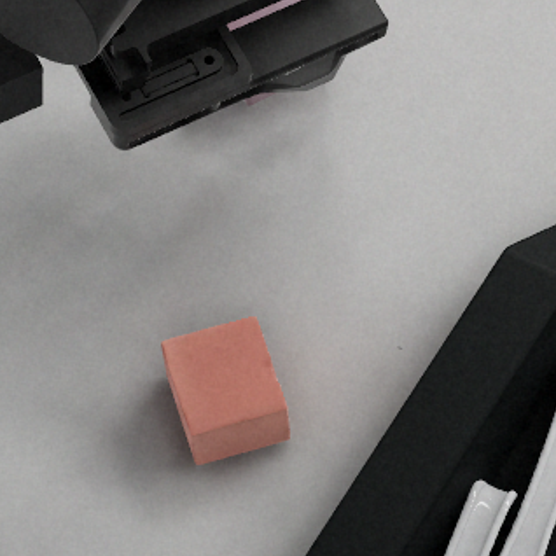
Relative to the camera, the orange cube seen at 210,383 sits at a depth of 945 mm.
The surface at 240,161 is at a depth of 1011 mm.
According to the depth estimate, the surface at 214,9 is 892 mm from the camera.
